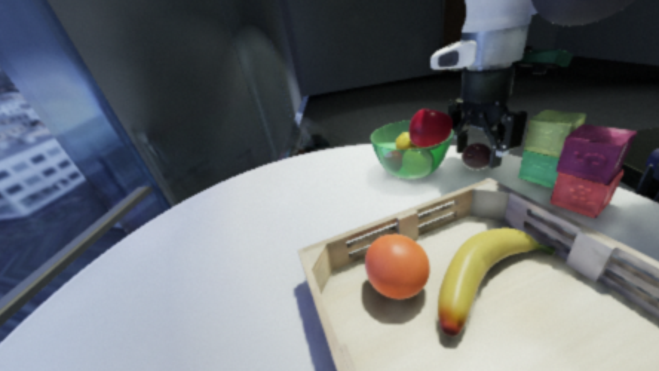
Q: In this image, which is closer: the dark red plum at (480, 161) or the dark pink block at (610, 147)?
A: The dark pink block
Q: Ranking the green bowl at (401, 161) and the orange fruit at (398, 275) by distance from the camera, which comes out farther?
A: The green bowl
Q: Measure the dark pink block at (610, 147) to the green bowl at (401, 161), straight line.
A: Roughly 25.9 centimetres
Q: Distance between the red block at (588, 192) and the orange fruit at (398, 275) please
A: Roughly 29.8 centimetres
